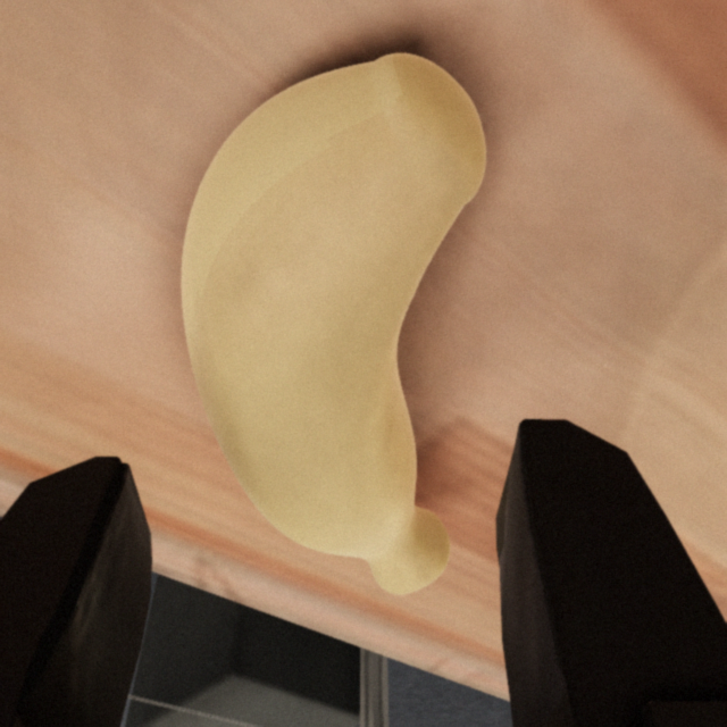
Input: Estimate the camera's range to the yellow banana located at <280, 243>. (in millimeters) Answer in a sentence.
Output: The yellow banana located at <280, 243> sits 79 millimeters from the camera.
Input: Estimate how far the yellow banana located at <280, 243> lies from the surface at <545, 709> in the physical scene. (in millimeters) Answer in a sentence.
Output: From the surface at <545, 709> to the yellow banana located at <280, 243> it is 53 millimeters.
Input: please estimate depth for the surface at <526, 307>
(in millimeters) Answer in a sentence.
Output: The photo places the surface at <526, 307> at a depth of 121 millimeters.
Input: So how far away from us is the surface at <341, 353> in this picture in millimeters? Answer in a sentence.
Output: The photo places the surface at <341, 353> at a depth of 90 millimeters.
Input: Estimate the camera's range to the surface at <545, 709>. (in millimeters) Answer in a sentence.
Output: The range from the camera to the surface at <545, 709> is 76 millimeters.
